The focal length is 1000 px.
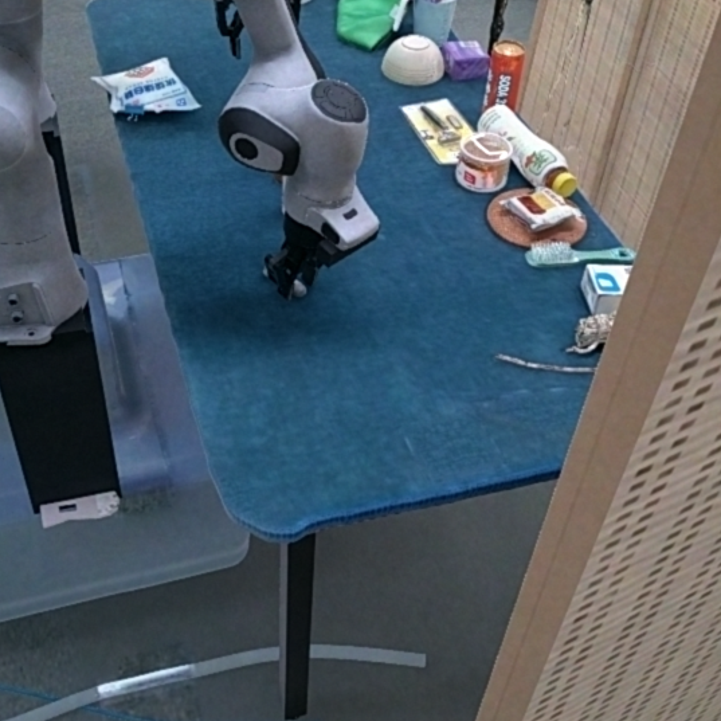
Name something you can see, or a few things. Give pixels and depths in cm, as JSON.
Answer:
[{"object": "white wrapped snack", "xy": [555, 210], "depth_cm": 157.1}, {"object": "packaged razor", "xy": [450, 125], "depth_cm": 178.6}, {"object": "white sugar bag", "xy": [163, 82], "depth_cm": 176.0}, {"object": "beige bowl", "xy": [410, 69], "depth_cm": 186.7}, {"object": "orange drink can", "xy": [509, 89], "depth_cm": 173.6}]

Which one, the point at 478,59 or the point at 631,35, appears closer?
the point at 478,59

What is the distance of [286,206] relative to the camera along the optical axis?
1.280 metres

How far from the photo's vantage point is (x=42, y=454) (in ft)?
4.972

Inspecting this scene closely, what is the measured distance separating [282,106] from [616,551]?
71.2 centimetres

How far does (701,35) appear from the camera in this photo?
220.8 centimetres

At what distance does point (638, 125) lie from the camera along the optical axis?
2509 millimetres

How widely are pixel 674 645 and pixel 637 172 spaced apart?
1885mm

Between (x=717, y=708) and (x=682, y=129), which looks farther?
(x=717, y=708)

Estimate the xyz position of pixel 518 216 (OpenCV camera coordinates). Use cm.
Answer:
(24.8, -22.6, 157.8)

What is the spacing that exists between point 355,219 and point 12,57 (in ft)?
1.462

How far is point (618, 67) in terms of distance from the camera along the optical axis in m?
2.552

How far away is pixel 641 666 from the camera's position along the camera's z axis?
856 millimetres

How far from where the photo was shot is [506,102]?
1.754 meters

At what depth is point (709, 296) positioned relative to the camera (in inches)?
19.71

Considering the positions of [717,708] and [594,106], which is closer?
[717,708]

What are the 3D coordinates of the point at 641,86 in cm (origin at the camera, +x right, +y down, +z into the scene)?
(68.9, -67.4, 246.9)

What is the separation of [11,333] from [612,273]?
0.847 m
